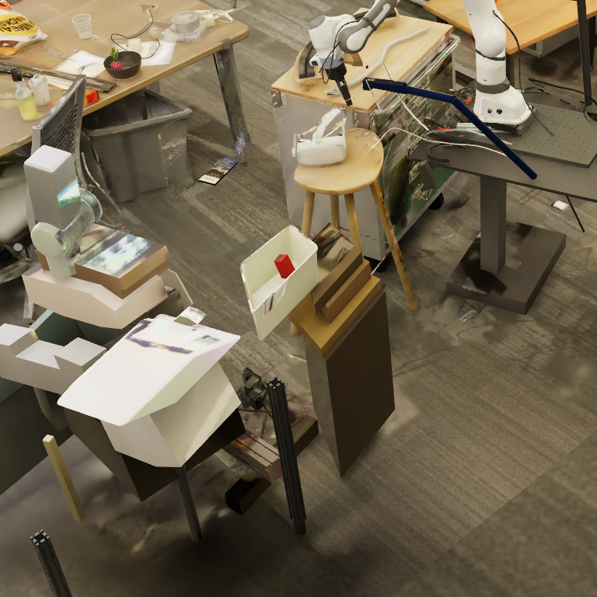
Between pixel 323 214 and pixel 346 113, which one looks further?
pixel 323 214

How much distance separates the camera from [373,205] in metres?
4.85

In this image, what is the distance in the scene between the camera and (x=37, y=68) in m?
5.40

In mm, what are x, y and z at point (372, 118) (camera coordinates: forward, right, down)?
(4591, 287, -695)

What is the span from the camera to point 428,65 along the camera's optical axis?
486.6 cm

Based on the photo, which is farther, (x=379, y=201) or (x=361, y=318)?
(x=379, y=201)

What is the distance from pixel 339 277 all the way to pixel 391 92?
1.05 metres

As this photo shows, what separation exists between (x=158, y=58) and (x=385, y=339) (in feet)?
6.35

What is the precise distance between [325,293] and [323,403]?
1.595 ft

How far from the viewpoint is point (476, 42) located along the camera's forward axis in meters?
4.34

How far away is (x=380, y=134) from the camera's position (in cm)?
466.9

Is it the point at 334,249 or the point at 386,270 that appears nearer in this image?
the point at 334,249

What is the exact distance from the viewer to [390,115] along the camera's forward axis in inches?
184.88

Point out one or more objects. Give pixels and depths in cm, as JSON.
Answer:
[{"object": "white paper", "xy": [161, 52], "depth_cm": 543.2}, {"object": "white vr headset", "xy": [312, 155], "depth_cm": 445.9}, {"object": "tall dark box", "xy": [361, 399], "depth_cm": 421.3}, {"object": "wooden stool", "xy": [364, 170], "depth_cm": 444.6}]

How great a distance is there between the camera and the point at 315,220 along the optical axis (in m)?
5.11

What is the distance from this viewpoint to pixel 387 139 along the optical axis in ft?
15.53

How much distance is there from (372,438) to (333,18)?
5.039 feet

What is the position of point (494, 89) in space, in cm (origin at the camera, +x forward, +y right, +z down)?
(448.5, 74.1, -78.8)
